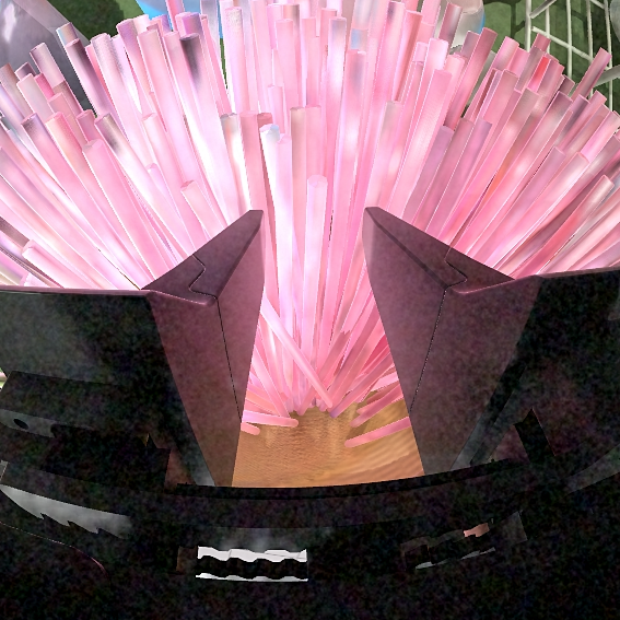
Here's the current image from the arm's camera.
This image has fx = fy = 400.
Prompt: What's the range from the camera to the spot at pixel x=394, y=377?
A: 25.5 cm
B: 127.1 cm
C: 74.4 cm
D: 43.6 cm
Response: A

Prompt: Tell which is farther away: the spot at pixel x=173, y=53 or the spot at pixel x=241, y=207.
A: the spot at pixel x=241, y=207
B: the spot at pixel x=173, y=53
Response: A

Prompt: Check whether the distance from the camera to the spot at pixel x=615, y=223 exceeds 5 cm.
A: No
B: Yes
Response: B

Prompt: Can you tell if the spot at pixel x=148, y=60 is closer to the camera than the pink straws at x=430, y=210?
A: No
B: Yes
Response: B

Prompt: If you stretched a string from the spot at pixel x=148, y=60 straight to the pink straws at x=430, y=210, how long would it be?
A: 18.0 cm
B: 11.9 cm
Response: B

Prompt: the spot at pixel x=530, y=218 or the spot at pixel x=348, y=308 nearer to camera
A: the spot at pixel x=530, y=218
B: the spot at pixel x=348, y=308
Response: A

